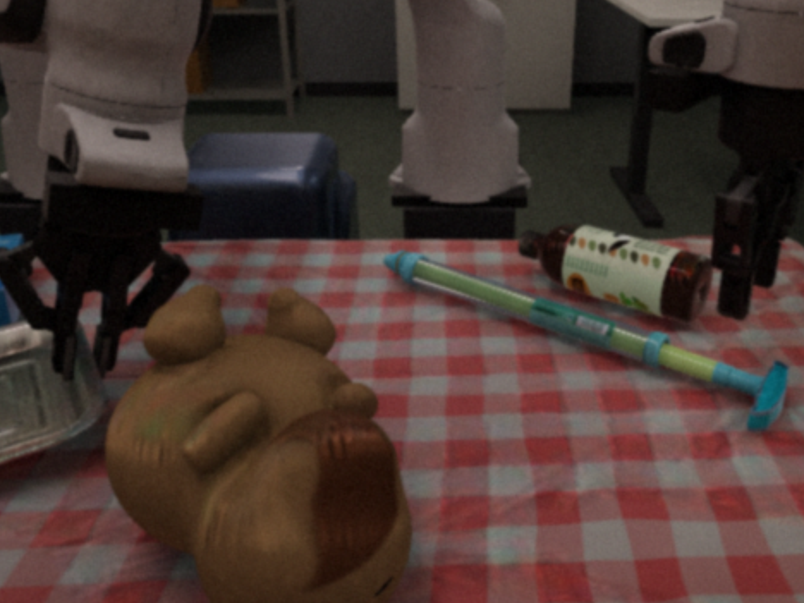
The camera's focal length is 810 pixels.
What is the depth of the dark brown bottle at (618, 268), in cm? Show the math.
True size ≈ 17.7 cm
Edges: (534, 245), (709, 293)
Apparent size = √((709 − 534)² + (293 − 245)²) = 181 px
Distance = focal length × true size / apparent size = 810 × 17.7 / 181 = 79.2 cm
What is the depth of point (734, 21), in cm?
51.9
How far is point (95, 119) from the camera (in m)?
0.514
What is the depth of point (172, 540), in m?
0.431
